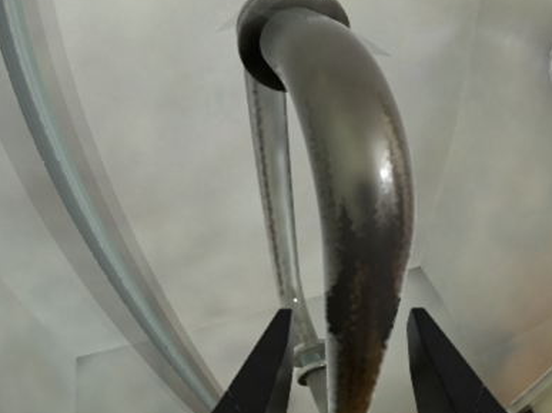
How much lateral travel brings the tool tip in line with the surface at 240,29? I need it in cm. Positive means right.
-2.9
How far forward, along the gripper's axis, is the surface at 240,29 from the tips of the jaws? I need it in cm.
2.2
